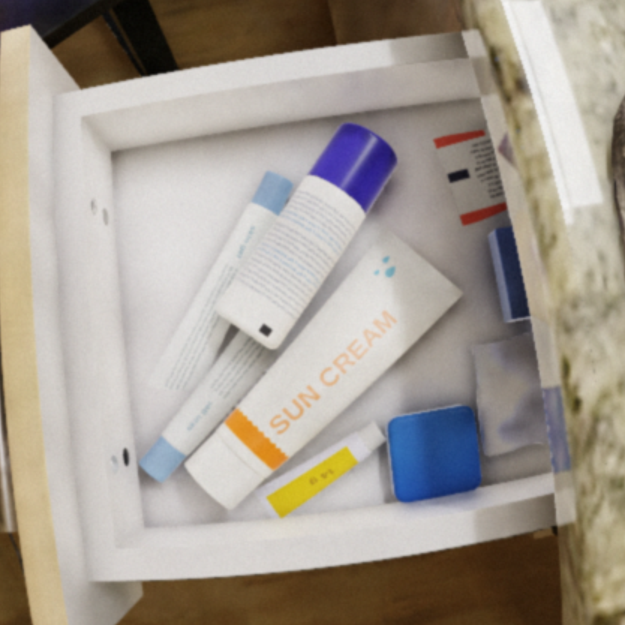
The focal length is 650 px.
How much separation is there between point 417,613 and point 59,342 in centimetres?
90.5

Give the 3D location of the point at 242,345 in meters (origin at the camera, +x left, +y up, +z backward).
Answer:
(0.036, -0.017, -0.333)

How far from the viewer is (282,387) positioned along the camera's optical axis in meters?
0.312

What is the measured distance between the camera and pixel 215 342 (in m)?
0.336

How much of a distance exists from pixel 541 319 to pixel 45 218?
222mm

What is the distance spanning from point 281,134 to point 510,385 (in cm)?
18.5

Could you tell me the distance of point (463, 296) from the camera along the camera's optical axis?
340 millimetres

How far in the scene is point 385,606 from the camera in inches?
39.16

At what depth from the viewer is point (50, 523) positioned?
25.0 centimetres

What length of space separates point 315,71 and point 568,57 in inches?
5.00

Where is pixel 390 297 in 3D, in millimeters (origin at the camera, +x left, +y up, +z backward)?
(-40, 7, -330)

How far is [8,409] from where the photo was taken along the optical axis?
25.6 centimetres

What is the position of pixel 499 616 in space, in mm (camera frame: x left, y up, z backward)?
(-322, -513, -989)

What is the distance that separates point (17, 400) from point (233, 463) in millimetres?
103

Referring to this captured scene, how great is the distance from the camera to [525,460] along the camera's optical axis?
32.9 centimetres

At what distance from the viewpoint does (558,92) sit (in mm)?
227

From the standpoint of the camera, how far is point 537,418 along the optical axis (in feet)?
1.071
